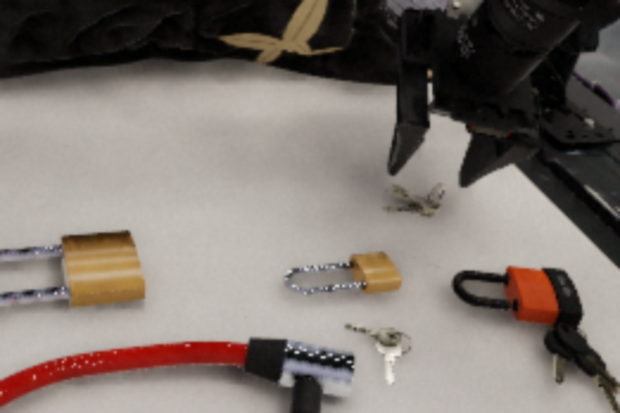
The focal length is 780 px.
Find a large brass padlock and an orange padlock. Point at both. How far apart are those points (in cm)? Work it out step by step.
Large brass padlock: pixel (91, 255), depth ≈ 49.1 cm
Orange padlock: pixel (542, 293), depth ≈ 52.6 cm
Gap across the image ≈ 29.8 cm
Depth gap = 52.6 − 49.1 = 3.5 cm
Total distance = √(gap across the image² + depth gap²) = √(29.8² + 3.5²) = 30.0 cm
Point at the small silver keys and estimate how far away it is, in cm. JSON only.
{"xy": [393, 352], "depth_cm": 48.1}
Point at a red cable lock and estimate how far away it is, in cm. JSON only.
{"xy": [319, 371], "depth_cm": 43.3}
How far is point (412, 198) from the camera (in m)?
0.63
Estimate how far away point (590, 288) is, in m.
0.57
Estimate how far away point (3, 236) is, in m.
0.52
